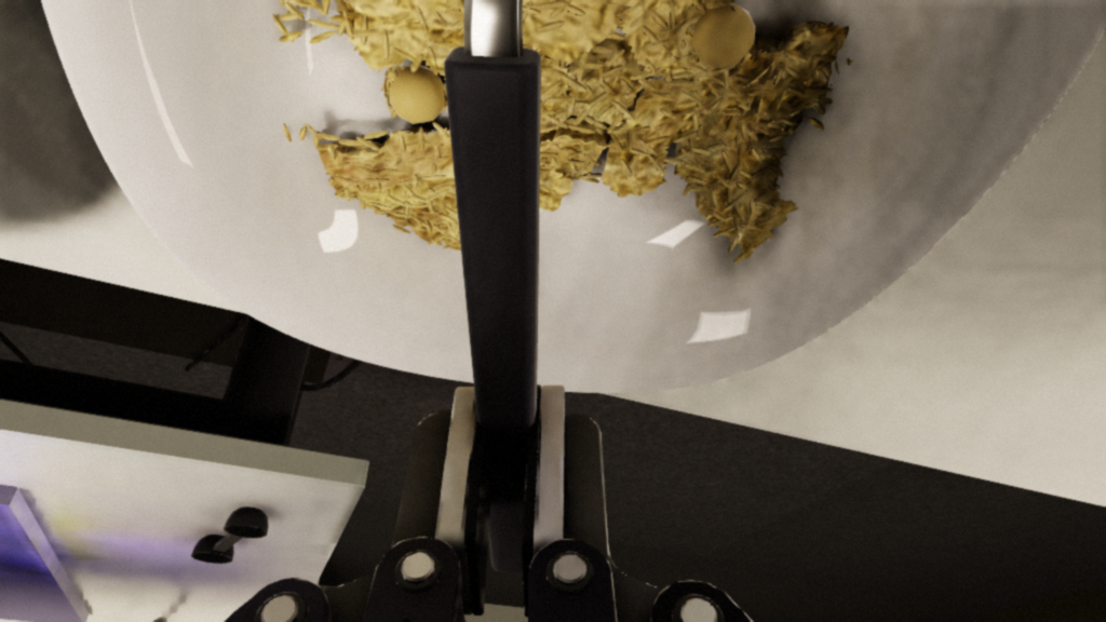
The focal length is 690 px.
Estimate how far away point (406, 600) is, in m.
0.099
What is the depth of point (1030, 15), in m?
0.136
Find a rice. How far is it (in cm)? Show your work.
Pixel: (637, 156)
Opposite edges: (634, 129), (637, 195)
Apparent size = sqrt((637 - 634)**2 + (195 - 129)**2) = 66 px
Real size ~ 1.9 cm
Depth = focal length * real size / apparent size = 690 * 1.9 / 66 = 19.9 cm
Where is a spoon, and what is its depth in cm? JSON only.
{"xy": [506, 95], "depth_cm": 8.8}
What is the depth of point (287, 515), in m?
0.412
